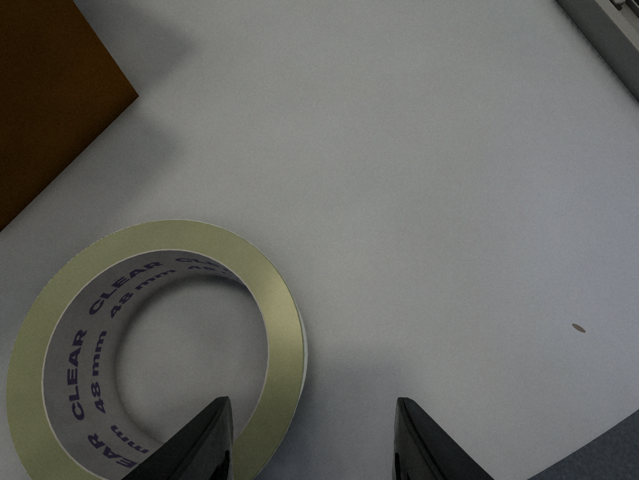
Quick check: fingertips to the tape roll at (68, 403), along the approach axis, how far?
The tape roll at (68, 403): 3.2 centimetres.

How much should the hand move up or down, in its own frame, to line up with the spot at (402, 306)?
Move the gripper 1.4 centimetres down.

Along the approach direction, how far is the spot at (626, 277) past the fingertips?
Estimated 9.3 centimetres.

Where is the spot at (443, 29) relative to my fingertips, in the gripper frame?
Move the gripper 8.1 centimetres right, 12.7 centimetres up and 18.7 centimetres forward.

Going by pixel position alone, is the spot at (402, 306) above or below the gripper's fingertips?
In the picture, the spot at (402, 306) is above the gripper's fingertips.

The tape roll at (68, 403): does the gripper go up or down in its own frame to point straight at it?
Go down.

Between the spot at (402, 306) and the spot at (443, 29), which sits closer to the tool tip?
It's the spot at (402, 306).

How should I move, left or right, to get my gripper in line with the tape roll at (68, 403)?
Left, as far as I can tell.

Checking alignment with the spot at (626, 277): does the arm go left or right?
Pretty sure it's right.

